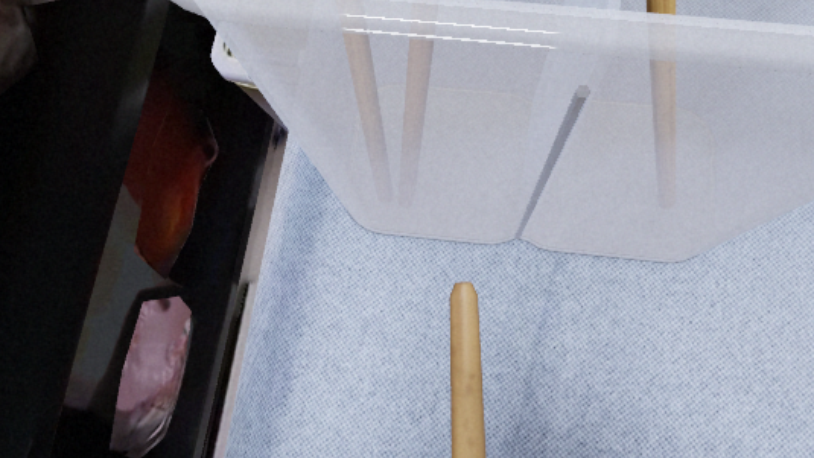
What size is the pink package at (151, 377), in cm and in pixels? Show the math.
Physical size ≈ 24.5 cm
Opposite edges: (132, 457), (172, 296)
Apparent size = √((172 − 132)² + (457 − 296)²) = 166 px
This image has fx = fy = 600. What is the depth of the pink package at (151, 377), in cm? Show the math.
Depth = focal length × physical size / apparent size = 600 × 24.5 / 166 = 88.6 cm
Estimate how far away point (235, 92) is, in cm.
106.7
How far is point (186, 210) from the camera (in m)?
0.923
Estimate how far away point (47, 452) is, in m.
0.604
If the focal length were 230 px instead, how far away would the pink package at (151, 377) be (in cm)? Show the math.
Depth = focal length × physical size / apparent size = 230 × 24.5 / 166 = 33.9 cm
